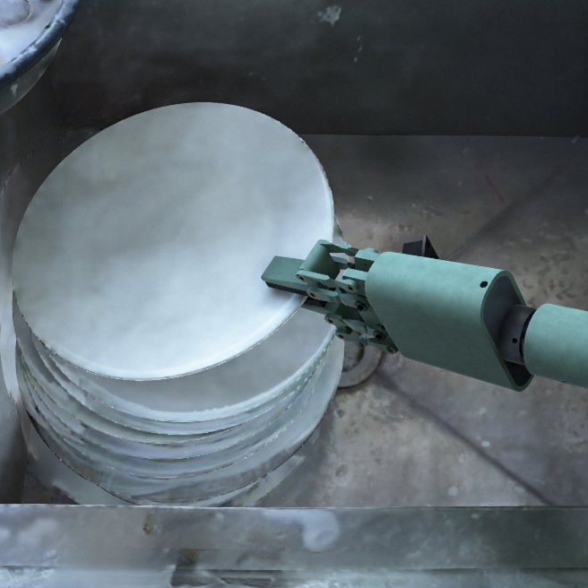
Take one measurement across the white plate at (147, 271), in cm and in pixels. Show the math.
Actual size ≈ 26.7 cm
Edge pixels: (23, 316), (322, 166)
Size in pixels = sqrt((322 - 23)^2 + (316 - 166)^2) = 335 px
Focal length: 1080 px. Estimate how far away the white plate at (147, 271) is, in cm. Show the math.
Distance from the camera = focal length * actual size / size in pixels = 1080 * 26.7 / 335 = 86.1 cm
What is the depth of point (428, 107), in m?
1.16
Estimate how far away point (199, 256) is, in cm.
86.7
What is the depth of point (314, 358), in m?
0.87
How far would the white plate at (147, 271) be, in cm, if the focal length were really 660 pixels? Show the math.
Distance from the camera = focal length * actual size / size in pixels = 660 * 26.7 / 335 = 52.6 cm
